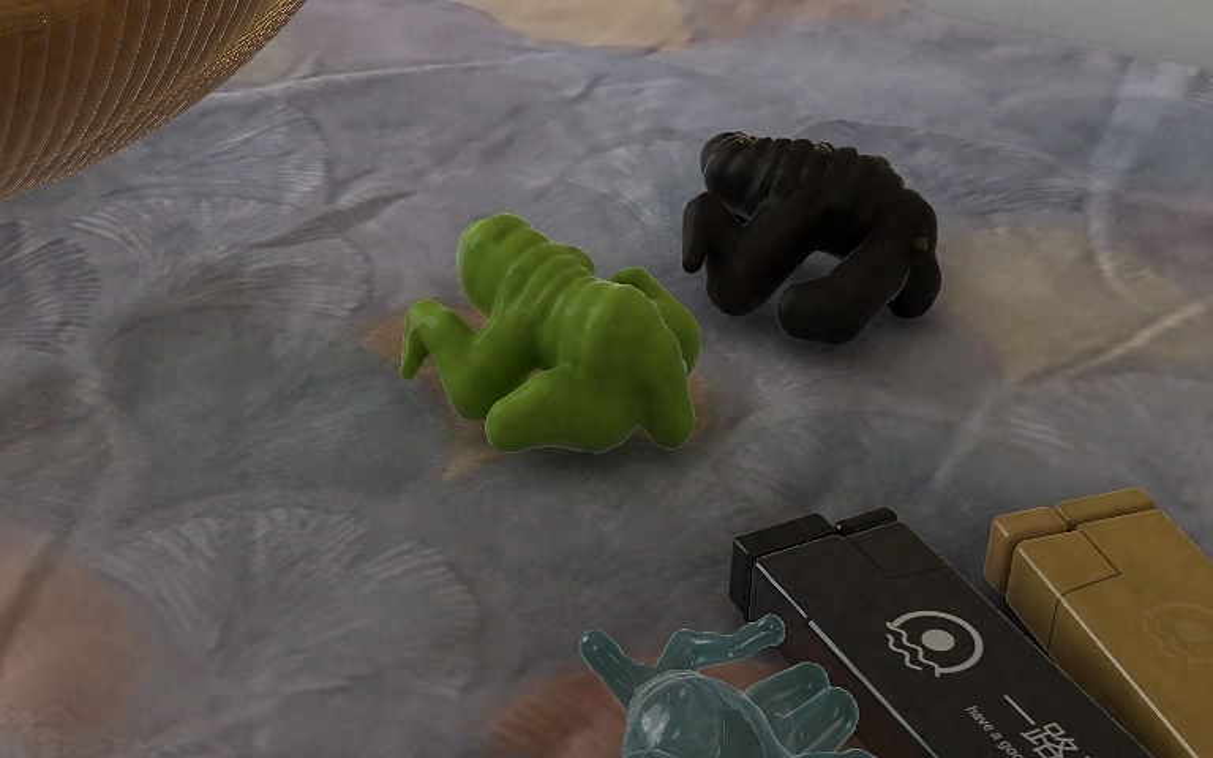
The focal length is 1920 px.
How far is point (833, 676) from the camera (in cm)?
24.1
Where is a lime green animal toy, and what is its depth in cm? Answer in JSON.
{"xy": [593, 326], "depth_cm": 28.0}
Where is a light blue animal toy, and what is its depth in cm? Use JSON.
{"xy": [792, 719], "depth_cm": 22.1}
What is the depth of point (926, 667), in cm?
23.6
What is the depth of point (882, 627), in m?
0.243
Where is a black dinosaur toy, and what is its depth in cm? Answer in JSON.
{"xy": [878, 266], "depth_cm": 31.5}
